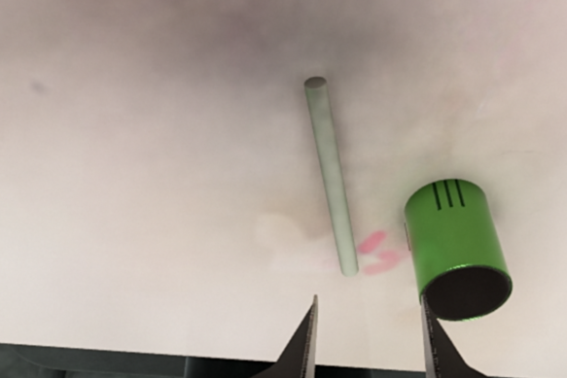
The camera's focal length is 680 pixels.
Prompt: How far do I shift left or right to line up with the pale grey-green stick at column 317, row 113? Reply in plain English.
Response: The left/right gap between the gripper fingers and the pale grey-green stick measures 1.8 centimeters left.

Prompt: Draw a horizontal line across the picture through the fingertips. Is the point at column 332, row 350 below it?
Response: Yes.

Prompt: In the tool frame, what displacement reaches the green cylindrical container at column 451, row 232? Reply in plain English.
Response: In the gripper frame, the offset from the fingertips to the green cylindrical container at column 451, row 232 is 3.1 centimeters right, 3.9 centimeters down and 8.6 centimeters forward.

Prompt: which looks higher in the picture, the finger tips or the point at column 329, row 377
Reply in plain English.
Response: The finger tips are higher in the picture.

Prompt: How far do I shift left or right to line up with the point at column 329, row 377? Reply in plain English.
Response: The left/right gap between the gripper fingers and the point at column 329, row 377 measures 2.3 centimeters left.

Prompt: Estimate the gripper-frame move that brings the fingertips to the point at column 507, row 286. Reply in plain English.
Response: The TCP reaches the point at column 507, row 286 after a tool-frame translation of 5.2 centimeters right, 5.7 centimeters down and 7.7 centimeters forward.

